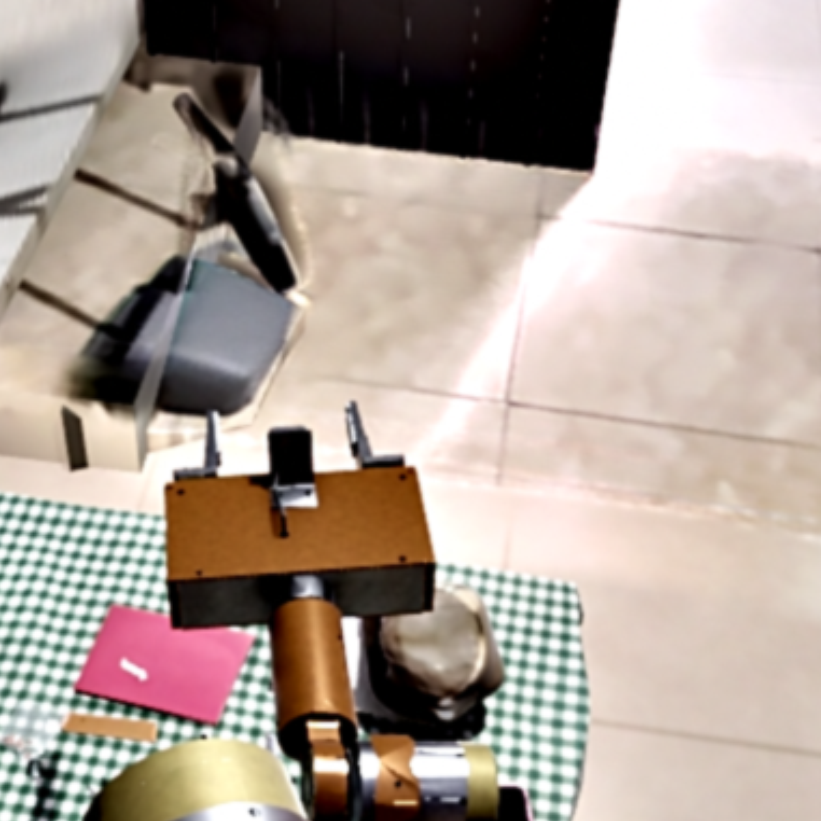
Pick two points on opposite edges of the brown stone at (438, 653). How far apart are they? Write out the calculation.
Real span ≈ 11.1 cm
Edges: (370, 688), (493, 627)
Span in the image = √((493 − 370)² + (688 − 627)²) = 137 px
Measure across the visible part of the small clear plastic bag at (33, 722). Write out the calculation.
Real span ≈ 4.6 cm
Edges: (15, 751), (46, 704)
Span in the image = √((46 − 15)² + (751 − 704)²) = 56 px
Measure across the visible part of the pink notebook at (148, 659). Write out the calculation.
Real span ≈ 12.3 cm
Edges: (93, 646), (236, 680)
Span in the image = √((236 − 93)² + (680 − 646)²) = 147 px
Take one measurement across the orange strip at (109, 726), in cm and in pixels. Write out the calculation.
Real span ≈ 7.4 cm
Edges: (62, 721), (154, 732)
Span in the image = √((154 − 62)² + (732 − 721)²) = 93 px
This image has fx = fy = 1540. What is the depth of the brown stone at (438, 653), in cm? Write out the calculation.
Distance from the camera = focal length × real span ÷ span in the image = 1540 × 11.1 ÷ 137 = 124.8 cm
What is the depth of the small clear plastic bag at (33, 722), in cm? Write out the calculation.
Distance from the camera = focal length × real span ÷ span in the image = 1540 × 4.6 ÷ 56 = 126.5 cm
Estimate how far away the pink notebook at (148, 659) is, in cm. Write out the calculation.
Distance from the camera = focal length × real span ÷ span in the image = 1540 × 12.3 ÷ 147 = 128.9 cm
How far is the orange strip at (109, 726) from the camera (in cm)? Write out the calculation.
Distance from the camera = focal length × real span ÷ span in the image = 1540 × 7.4 ÷ 93 = 122.5 cm
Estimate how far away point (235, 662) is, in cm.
124.7
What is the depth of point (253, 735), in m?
1.20
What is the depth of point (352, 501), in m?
0.93
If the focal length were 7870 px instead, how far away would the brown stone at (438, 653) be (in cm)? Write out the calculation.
Distance from the camera = focal length × real span ÷ span in the image = 7870 × 11.1 ÷ 137 = 637.6 cm
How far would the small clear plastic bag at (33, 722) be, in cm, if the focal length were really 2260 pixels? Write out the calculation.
Distance from the camera = focal length × real span ÷ span in the image = 2260 × 4.6 ÷ 56 = 185.6 cm
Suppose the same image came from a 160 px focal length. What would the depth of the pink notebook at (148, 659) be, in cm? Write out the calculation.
Distance from the camera = focal length × real span ÷ span in the image = 160 × 12.3 ÷ 147 = 13.4 cm
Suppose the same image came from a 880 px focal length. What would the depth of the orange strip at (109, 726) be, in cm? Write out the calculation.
Distance from the camera = focal length × real span ÷ span in the image = 880 × 7.4 ÷ 93 = 70.0 cm
